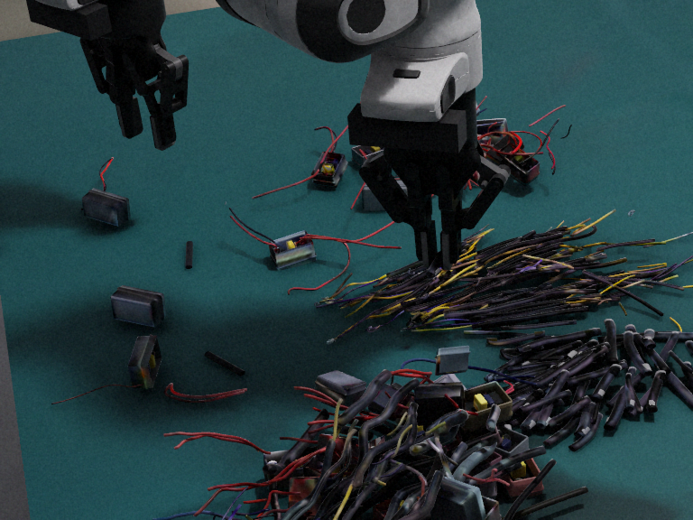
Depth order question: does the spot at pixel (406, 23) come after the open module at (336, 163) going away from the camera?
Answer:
no
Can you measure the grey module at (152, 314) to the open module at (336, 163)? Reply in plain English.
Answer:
About 0.32 metres, straight-line.
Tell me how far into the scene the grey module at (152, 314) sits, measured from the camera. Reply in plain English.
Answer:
About 1.52 metres.
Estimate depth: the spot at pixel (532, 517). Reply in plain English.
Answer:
Maybe 1.27 metres.
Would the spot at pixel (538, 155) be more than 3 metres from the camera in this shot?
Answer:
no
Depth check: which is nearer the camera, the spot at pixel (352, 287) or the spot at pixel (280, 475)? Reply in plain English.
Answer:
The spot at pixel (280, 475) is nearer the lens.
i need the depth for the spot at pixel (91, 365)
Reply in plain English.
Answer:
Around 1.50 metres.
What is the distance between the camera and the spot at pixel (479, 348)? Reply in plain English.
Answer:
Roughly 1.47 metres from the viewpoint.
